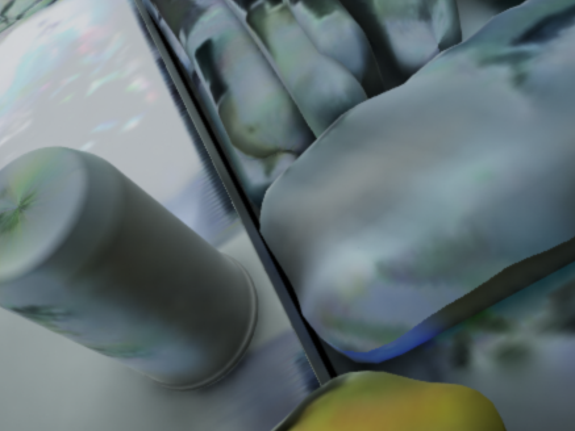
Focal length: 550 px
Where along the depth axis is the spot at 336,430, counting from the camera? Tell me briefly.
Around 25.7 centimeters.
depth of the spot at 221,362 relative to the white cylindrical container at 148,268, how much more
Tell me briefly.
Approximately 6.7 centimeters.
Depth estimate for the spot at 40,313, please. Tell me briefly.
26.1 centimeters from the camera.
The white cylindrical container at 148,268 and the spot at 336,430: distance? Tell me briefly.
roughly 12.1 centimeters
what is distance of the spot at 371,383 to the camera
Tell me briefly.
27.3 centimeters from the camera.
